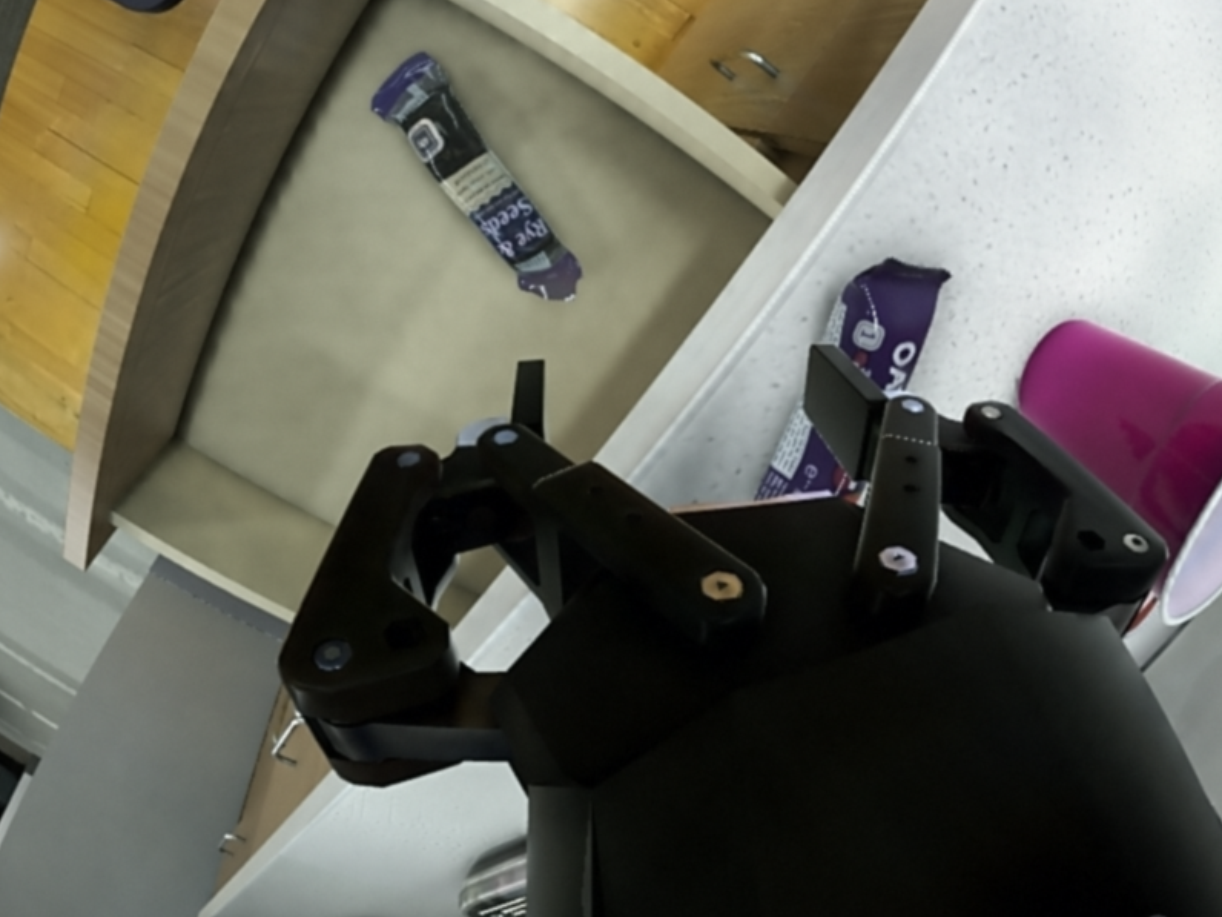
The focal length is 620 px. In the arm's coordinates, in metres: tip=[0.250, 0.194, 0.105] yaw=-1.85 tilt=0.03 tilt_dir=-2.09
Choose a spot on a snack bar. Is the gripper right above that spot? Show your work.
Snack bar: at (476, 183)
Going straight down, the gripper lands at: (598, 227)
Offset right in the image ≈ -0.066 m
Offset up in the image ≈ 0.033 m
Image right, in the arm's axes = (cos(yaw), sin(yaw)) = (cos(-1.85), sin(-1.85)) = (-0.276, -0.961)
Image up, in the arm's axes = (-sin(yaw), cos(yaw)) = (0.961, -0.276)
Move = offset right * image right + offset up * image up = -0.066 * (-0.276, -0.961) + 0.033 * (0.961, -0.276) = (0.050, 0.054) m
Target = tip + move = (0.250, 0.194) + (0.050, 0.054) = (0.300, 0.248) m
Length of the move = sqrt(0.050^2 + 0.054^2) = 0.074 m
Lined up (within 0.02 m)? 0.074 >= 0.02, so no
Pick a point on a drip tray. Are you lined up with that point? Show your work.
Drip tray: at (485, 876)
Going straight down, the gripper lands at: (598, 227)
Offset right in the image ≈ -0.110 m
Offset up in the image ≈ -0.396 m
Image right, in the arm's axes = (cos(yaw), sin(yaw)) = (cos(-1.85), sin(-1.85)) = (-0.276, -0.961)
Image up, in the arm's axes = (-sin(yaw), cos(yaw)) = (0.961, -0.276)
Move = offset right * image right + offset up * image up = -0.110 * (-0.276, -0.961) + (-0.396) * (0.961, -0.276) = (-0.350, 0.215) m
Target = tip + move = (0.250, 0.194) + (-0.350, 0.215) = (-0.100, 0.409) m
Length of the move = sqrt((-0.350)^2 + 0.215^2) = 0.411 m
Lined up (within 0.02 m)? 0.411 >= 0.02, so no
